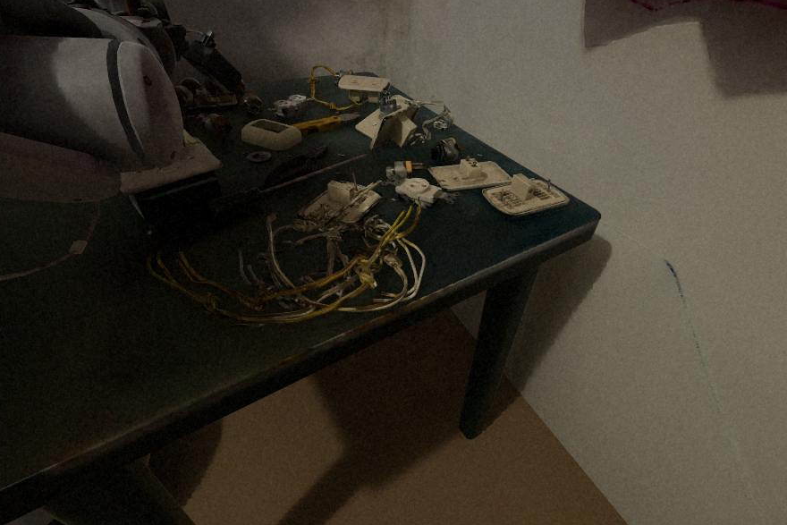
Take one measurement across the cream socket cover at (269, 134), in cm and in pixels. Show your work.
Physical span ≈ 9.6 cm
Endpoints: (242, 127), (299, 142)
Apparent span = √((299 - 242)² + (142 - 127)²) = 59 px
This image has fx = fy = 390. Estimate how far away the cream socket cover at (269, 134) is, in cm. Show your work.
Depth = focal length × physical span / apparent span = 390 × 9.6 / 59 = 63.5 cm
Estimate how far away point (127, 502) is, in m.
0.397
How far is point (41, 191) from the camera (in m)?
0.210
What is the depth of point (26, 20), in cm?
22.5
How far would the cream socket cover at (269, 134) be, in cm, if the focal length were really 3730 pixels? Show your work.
Depth = focal length × physical span / apparent span = 3730 × 9.6 / 59 = 606.9 cm
